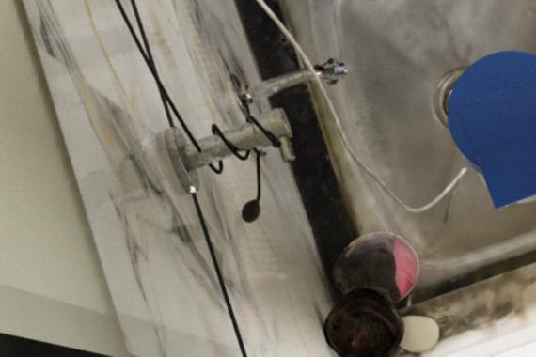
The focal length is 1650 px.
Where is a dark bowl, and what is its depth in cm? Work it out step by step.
Location: (350, 318)
Edge pixels: (324, 322), (403, 322)
Size in pixels = 403 − 324 = 79 px
Actual size ≈ 11.1 cm
Depth = focal length × actual size ÷ size in pixels = 1650 × 11.1 ÷ 79 = 231.8 cm
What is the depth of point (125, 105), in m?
1.564
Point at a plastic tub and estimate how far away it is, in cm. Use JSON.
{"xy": [406, 280], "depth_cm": 248.9}
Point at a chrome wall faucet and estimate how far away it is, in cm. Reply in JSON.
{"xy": [245, 98], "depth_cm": 230.9}
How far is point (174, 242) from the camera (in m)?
1.560
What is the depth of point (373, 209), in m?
2.572
